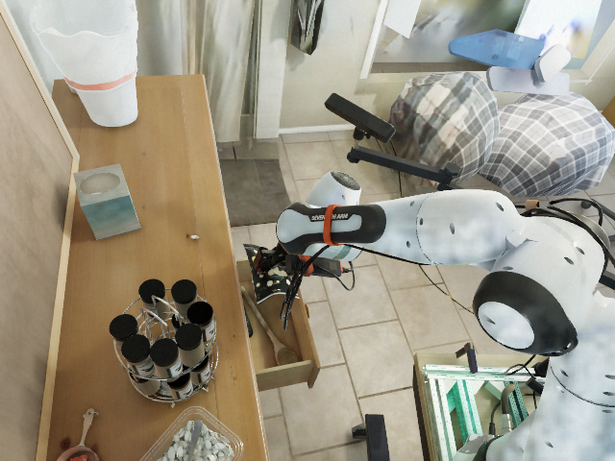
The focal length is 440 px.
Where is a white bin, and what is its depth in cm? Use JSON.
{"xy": [102, 51], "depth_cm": 110.0}
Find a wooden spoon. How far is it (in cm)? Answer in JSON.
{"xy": [282, 353], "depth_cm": 123.1}
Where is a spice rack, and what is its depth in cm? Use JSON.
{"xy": [161, 390], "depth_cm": 88.8}
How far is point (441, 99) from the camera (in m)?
2.119
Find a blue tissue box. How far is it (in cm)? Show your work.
Pixel: (101, 208)
Endpoints: (95, 168), (116, 235)
Size in pixels = sqrt((116 - 95)^2 + (235 - 168)^2) = 70 px
Actual size ≈ 17.1 cm
Distance from the camera = focal length * actual size / size in pixels = 440 * 17.1 / 70 = 107.5 cm
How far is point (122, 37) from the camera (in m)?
1.111
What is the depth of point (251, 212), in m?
2.336
